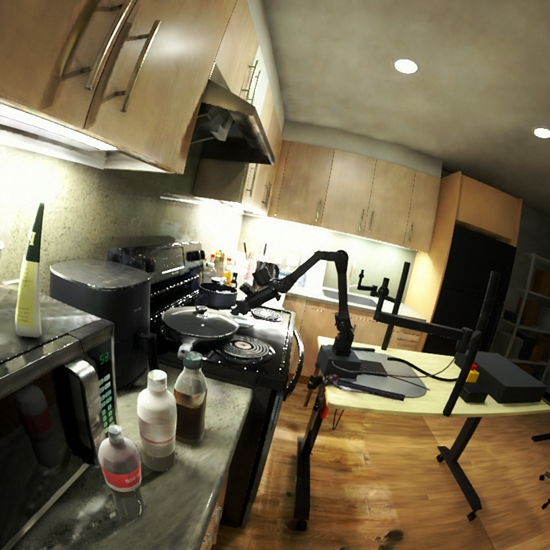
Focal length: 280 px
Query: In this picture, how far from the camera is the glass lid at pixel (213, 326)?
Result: 86.8 centimeters.
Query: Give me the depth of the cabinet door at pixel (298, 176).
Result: 247.8 centimeters.
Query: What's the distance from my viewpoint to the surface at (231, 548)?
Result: 81.0 centimeters.
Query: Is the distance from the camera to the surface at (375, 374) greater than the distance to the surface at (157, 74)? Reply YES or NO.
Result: YES.
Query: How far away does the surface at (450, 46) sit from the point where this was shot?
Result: 83.4 centimeters.
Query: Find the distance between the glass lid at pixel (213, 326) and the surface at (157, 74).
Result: 72.4 centimeters.
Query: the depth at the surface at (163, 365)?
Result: 81.2 centimeters.
